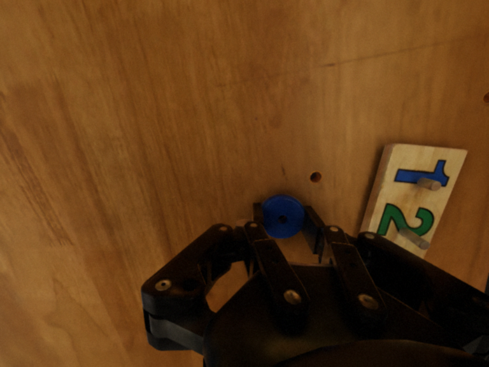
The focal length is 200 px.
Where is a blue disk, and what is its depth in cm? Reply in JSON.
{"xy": [290, 205], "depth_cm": 15.6}
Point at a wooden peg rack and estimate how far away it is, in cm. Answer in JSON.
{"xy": [407, 172], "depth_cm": 14.7}
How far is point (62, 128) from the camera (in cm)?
15.3
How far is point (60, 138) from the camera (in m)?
0.156
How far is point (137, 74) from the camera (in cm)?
14.2
